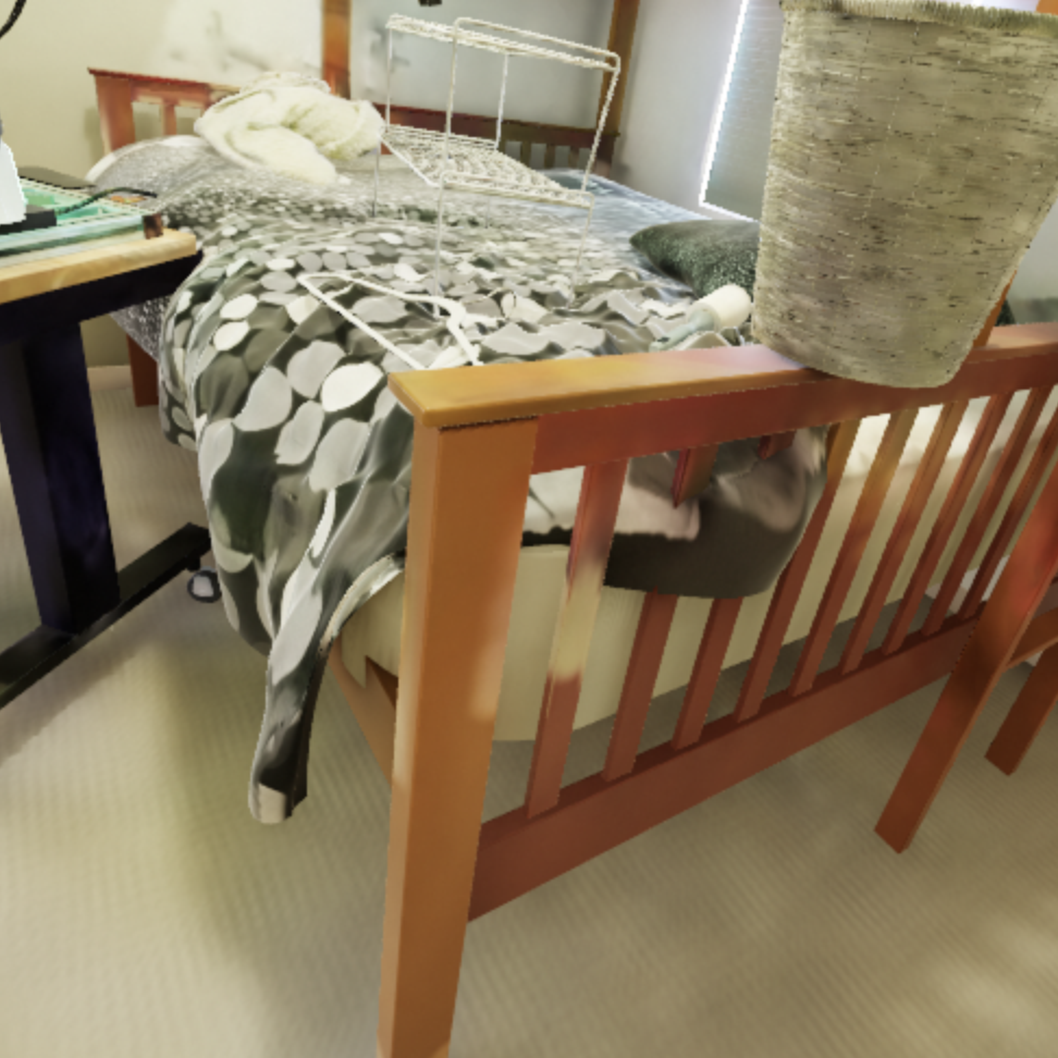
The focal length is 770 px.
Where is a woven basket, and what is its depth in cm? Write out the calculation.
Location: (889, 229)
Opposite edges: (931, 387), (967, 4)
Size in the image = √((967 - 931)² + (387 - 4)²) = 385 px
Actual size ≈ 28.2 cm
Distance = focal length · actual size / size in the image = 770 · 28.2 / 385 = 56.4 cm
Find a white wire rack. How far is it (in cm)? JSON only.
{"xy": [432, 157], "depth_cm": 129.5}
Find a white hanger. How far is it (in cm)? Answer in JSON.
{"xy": [460, 312], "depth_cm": 98.3}
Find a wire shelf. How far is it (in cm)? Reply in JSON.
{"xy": [456, 35], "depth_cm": 97.9}
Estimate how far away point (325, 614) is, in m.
0.70
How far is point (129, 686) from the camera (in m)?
1.40
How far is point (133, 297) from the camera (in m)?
1.22
